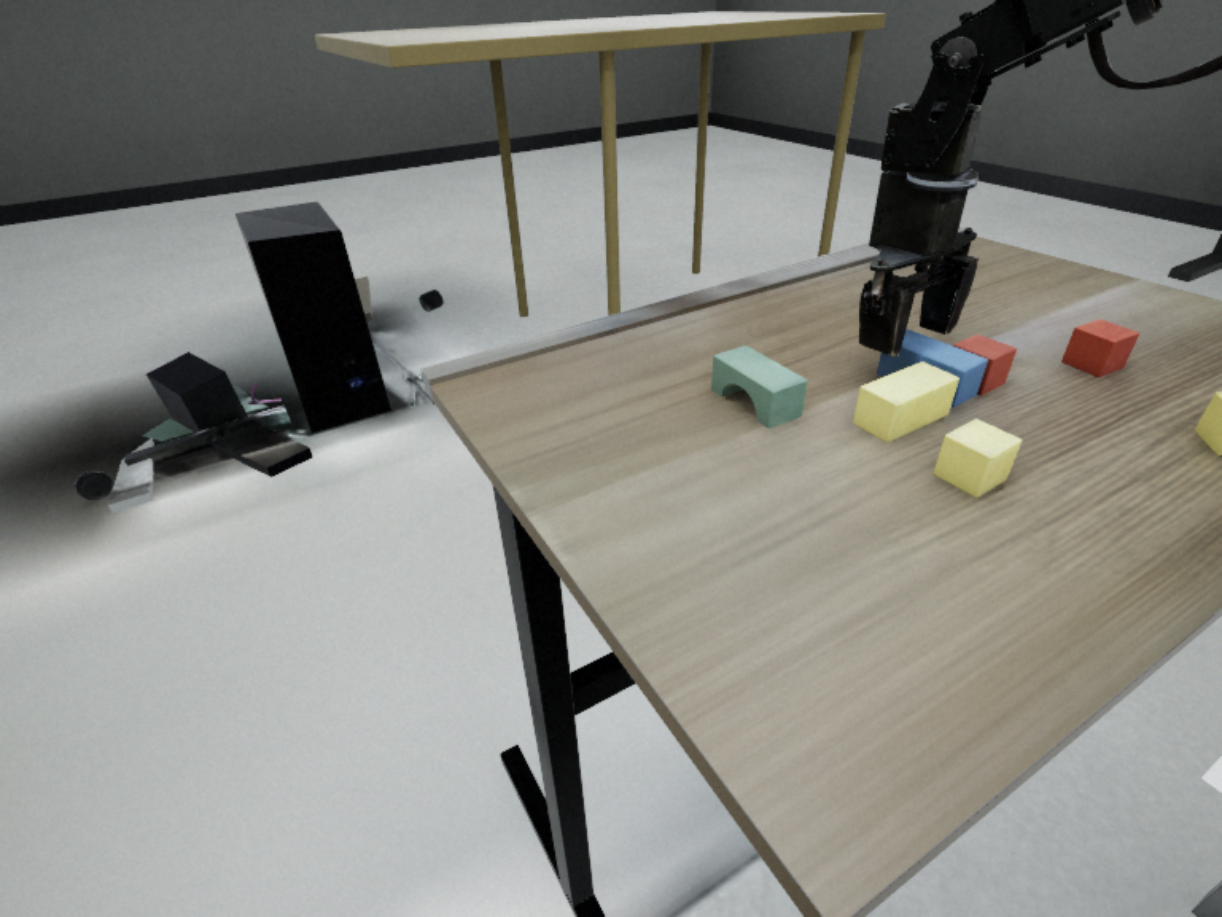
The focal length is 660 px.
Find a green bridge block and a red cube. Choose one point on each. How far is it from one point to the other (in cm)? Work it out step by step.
Green bridge block: at (769, 390), depth: about 41.4 cm
Red cube: at (998, 371), depth: about 44.9 cm
Gap across the image: about 16.5 cm
Depth gap = 44.9 - 41.4 = 3.5 cm
Distance = sqrt(gap across the image^2 + depth gap^2) = sqrt(16.5^2 + 3.5^2) = 16.9 cm
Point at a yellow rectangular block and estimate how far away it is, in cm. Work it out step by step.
Position in the image: (926, 394)
Edge pixels: (852, 422), (959, 380)
Apparent span = sqrt((959 - 852)^2 + (422 - 380)^2) = 115 px
Physical span: about 7.0 cm
Distance from the camera = focal length * physical span / apparent span = 660 * 7.0 / 115 = 40.2 cm
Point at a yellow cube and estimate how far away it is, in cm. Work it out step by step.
Position in the image: (966, 468)
Edge pixels: (942, 442), (1008, 472)
Apparent span = sqrt((1008 - 942)^2 + (472 - 442)^2) = 72 px
Physical span: about 4.2 cm
Distance from the camera = focal length * physical span / apparent span = 660 * 4.2 / 72 = 38.5 cm
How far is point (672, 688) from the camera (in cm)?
27.2
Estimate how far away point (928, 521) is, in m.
0.35
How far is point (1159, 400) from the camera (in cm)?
44.1
